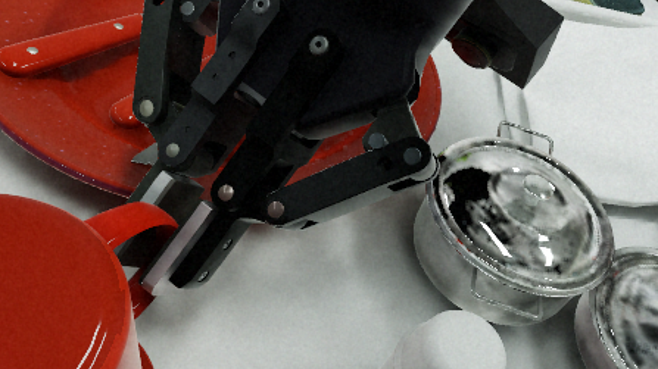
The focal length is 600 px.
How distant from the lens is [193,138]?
213mm

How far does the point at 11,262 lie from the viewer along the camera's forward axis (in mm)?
163

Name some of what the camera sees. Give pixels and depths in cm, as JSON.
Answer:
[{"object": "small steel pot", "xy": [462, 277], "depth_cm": 26.8}]

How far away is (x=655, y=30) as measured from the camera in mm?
448

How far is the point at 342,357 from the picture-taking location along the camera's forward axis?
0.839 ft

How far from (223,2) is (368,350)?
0.15m

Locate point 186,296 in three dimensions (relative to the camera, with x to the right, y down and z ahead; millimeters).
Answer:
(-60, 48, 261)

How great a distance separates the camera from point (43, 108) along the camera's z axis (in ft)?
0.95

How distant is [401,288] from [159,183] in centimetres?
12.8

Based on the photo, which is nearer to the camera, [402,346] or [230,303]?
[402,346]

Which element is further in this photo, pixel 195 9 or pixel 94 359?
pixel 195 9

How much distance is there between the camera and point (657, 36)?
0.44 metres

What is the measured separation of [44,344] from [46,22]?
0.24 meters

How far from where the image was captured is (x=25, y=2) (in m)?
0.34

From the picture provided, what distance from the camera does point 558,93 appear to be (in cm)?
39.9

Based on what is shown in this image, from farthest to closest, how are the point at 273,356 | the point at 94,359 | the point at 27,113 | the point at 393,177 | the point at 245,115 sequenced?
the point at 27,113 > the point at 273,356 > the point at 245,115 > the point at 393,177 > the point at 94,359

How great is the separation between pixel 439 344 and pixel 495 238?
0.285 feet

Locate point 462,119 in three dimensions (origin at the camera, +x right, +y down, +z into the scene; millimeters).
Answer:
(88, -42, 388)
